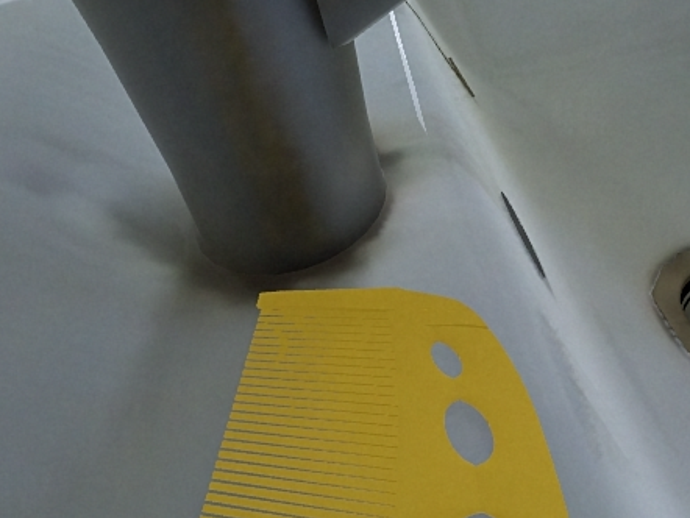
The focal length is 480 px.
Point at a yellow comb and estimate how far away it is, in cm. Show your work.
Position in the image: (384, 386)
Edge pixels: (229, 416), (561, 490)
Apparent span = sqrt((561 - 229)^2 + (490 - 416)^2) = 340 px
Actual span: about 5.4 cm
Distance from the camera = focal length * actual span / apparent span = 480 * 5.4 / 340 = 7.6 cm
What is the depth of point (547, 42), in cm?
28.2
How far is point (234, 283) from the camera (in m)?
0.11
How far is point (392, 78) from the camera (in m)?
0.15
